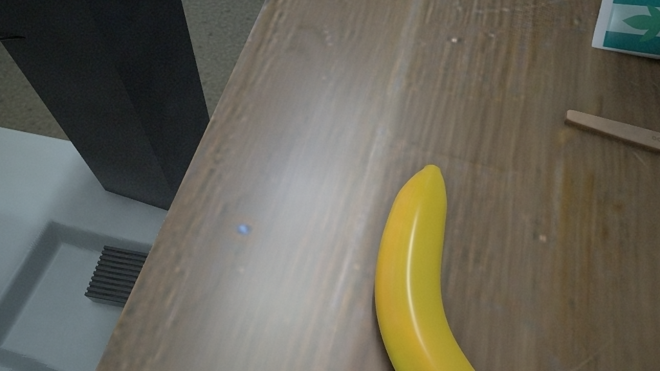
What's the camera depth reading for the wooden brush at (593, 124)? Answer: ~350 millimetres
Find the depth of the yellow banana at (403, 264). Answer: ~262 millimetres
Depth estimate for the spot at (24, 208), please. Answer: ~826 millimetres
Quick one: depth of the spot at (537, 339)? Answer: ~283 millimetres
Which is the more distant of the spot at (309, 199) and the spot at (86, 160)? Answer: The spot at (86, 160)
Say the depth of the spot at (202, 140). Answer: ~328 millimetres
